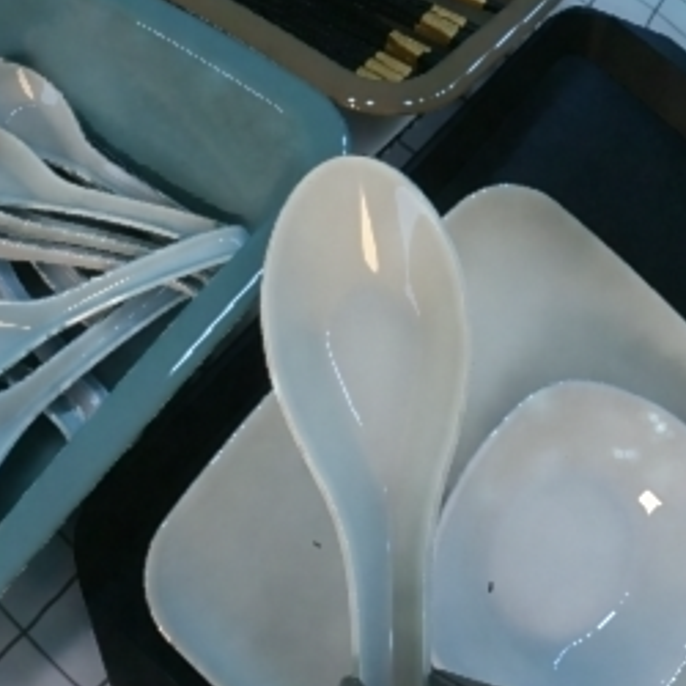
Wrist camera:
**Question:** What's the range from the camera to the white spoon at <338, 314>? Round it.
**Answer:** Roughly 12 centimeters from the viewpoint.

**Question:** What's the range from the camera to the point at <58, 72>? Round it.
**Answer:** Roughly 21 centimeters from the viewpoint.

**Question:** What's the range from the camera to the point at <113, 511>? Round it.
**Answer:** Roughly 20 centimeters from the viewpoint.

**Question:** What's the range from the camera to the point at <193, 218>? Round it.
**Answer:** Roughly 21 centimeters from the viewpoint.

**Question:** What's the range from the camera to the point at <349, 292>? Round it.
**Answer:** Roughly 12 centimeters from the viewpoint.

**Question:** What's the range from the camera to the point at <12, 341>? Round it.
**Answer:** Roughly 20 centimeters from the viewpoint.

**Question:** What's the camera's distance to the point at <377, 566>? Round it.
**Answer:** The point at <377, 566> sits about 10 centimeters away.

